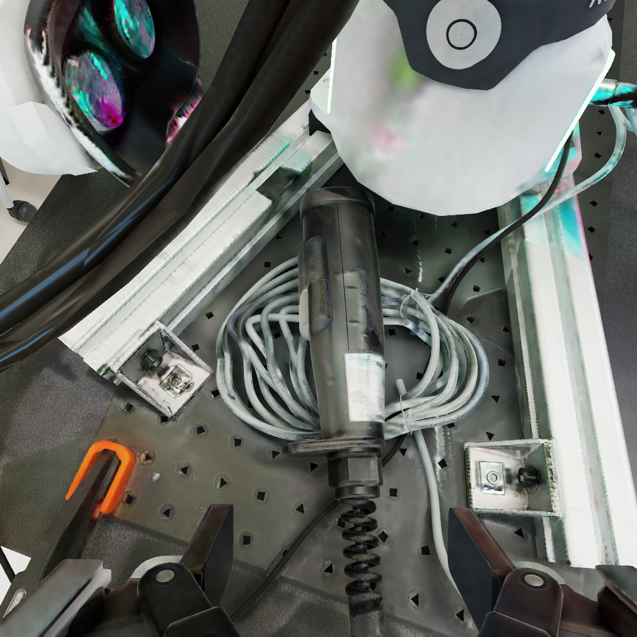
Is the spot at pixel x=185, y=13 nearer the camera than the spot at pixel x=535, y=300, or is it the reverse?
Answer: spot at pixel x=535, y=300
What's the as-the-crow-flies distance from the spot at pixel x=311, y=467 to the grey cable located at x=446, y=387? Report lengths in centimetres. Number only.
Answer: 9.7
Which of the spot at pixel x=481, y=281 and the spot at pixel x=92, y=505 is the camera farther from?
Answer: spot at pixel x=481, y=281
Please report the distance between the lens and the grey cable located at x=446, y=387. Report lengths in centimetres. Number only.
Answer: 27.0
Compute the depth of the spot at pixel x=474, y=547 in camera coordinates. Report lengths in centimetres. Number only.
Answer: 12.7
